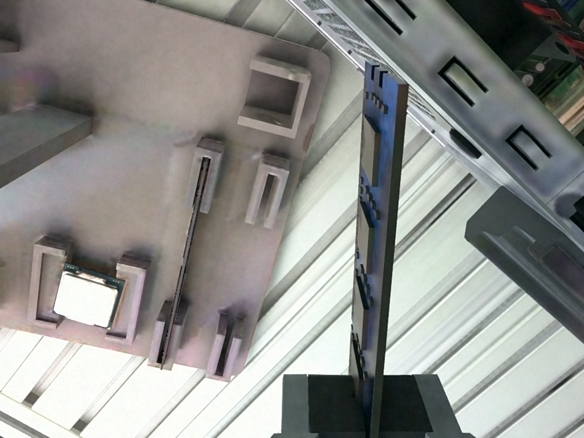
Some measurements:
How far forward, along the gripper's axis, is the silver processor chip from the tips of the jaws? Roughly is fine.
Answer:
18 cm along the approach axis.
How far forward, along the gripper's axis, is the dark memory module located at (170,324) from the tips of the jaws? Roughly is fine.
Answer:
16 cm along the approach axis.
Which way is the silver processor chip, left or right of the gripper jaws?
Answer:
Left!
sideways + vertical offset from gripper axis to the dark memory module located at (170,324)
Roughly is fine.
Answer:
The gripper should go 8 cm left and 9 cm down.
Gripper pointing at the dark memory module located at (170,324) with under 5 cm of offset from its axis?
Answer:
no
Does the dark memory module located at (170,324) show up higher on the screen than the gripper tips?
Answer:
Yes.
